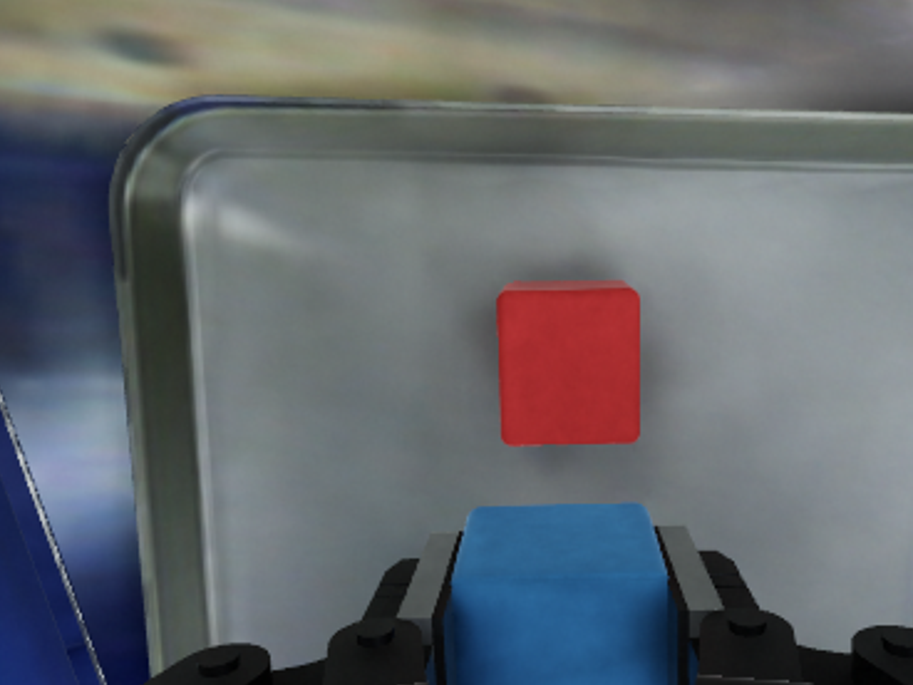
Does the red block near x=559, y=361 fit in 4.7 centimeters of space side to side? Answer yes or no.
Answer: yes
